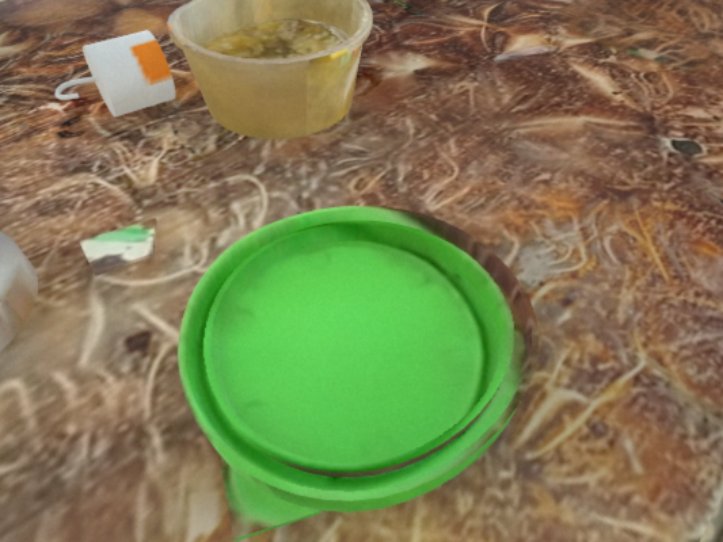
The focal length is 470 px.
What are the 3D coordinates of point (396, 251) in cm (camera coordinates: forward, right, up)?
(13.0, 1.0, 0.5)

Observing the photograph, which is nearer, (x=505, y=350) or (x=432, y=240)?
(x=505, y=350)

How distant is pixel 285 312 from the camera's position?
0.118m

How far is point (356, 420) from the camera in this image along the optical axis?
0.329 feet

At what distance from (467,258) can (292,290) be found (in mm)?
45

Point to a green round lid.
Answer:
(403,355)

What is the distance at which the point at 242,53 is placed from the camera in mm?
183

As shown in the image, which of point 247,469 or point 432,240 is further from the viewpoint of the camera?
point 432,240

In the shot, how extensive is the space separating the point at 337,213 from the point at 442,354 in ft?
0.159

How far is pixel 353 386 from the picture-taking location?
10.5 centimetres

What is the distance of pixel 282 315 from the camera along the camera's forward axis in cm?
11.7

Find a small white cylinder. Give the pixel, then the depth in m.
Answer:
(122,72), 0.168 m

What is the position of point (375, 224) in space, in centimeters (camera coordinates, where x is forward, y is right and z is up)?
(12.9, 0.4, 1.3)

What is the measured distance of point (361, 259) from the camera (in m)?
0.129

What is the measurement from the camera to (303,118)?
0.559 ft

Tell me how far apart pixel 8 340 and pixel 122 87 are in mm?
101

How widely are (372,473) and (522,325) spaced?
0.049 metres

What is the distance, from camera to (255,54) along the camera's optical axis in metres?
0.183

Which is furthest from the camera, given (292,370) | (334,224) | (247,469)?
(334,224)
